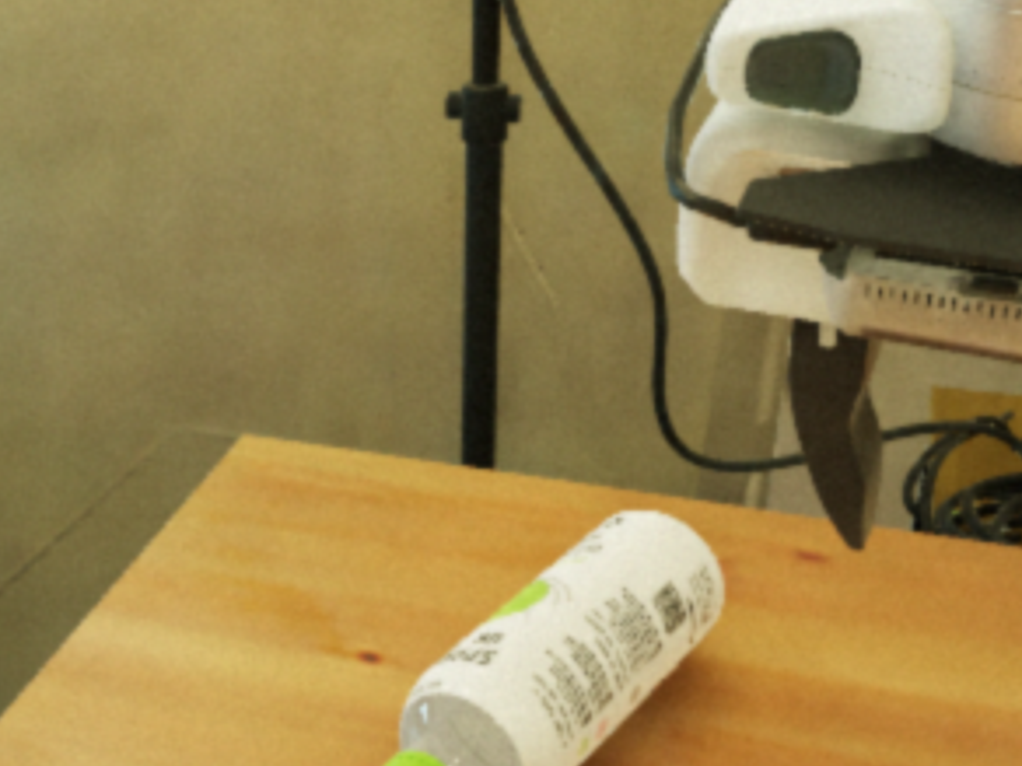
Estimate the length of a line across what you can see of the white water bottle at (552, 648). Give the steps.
True size ≈ 6.0 cm
Edges: (507, 603), (624, 720)
Size in pixels = √((624 − 507)² + (720 − 603)²) = 165 px
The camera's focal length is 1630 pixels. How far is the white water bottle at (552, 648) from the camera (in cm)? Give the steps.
Depth = focal length × true size ÷ size in pixels = 1630 × 6.0 ÷ 165 = 59.3 cm
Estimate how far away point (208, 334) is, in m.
1.220
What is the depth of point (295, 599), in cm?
71.2
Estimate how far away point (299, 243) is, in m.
1.216
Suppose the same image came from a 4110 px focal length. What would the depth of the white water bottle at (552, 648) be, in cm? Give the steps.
Depth = focal length × true size ÷ size in pixels = 4110 × 6.0 ÷ 165 = 149.5 cm
